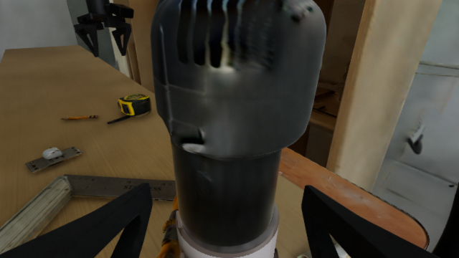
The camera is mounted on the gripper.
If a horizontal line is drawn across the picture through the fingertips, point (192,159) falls above it.
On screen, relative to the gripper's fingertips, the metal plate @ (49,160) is higher.
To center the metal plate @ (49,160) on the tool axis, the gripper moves 29.7 cm left and 13.7 cm down.
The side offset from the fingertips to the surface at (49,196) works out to 23.2 cm left.
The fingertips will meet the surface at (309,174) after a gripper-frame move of 13.6 cm right, 16.8 cm down and 23.8 cm forward.
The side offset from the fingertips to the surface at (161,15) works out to 2.4 cm left.
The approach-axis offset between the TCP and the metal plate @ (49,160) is 22.9 cm.
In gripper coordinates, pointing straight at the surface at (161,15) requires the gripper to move up.
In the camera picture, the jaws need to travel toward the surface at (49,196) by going down.
